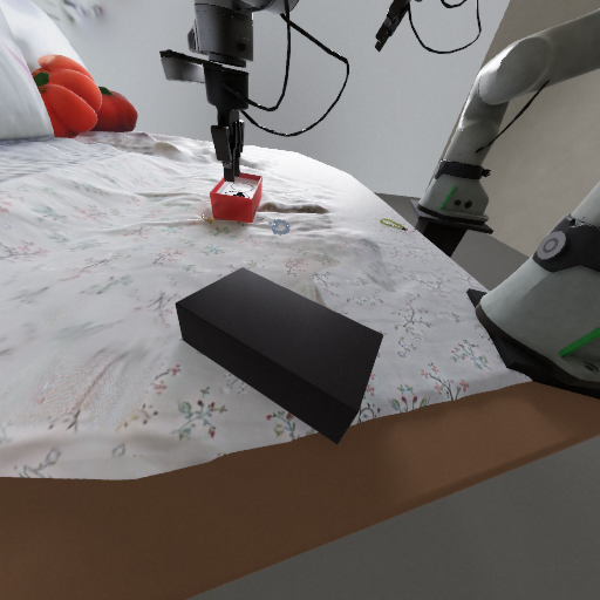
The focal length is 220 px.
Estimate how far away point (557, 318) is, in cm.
26.1
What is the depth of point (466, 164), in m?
0.66
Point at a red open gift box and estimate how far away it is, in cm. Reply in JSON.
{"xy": [236, 208], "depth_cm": 50.6}
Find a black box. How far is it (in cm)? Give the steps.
Location: (256, 321)
Edges: (206, 287), (364, 392)
Size in pixels = sqrt((364 - 206)**2 + (392 - 287)**2) = 190 px
Real size ~ 18.2 cm
Distance from the camera = focal length * real size / size in pixels = 220 * 18.2 / 190 = 21.1 cm
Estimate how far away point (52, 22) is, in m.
0.89
